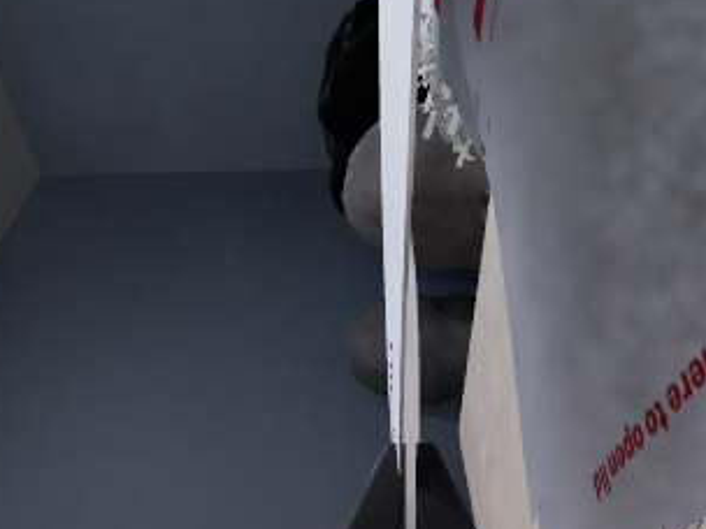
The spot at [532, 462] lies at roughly 302mm from the camera.
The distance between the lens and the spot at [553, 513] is 260mm.
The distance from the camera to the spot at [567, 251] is 231mm.
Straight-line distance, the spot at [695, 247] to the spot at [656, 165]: 29mm.
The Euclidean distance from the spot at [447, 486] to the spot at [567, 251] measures 163mm.
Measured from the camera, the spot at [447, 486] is 88mm away.
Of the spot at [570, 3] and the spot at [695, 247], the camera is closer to the spot at [695, 247].
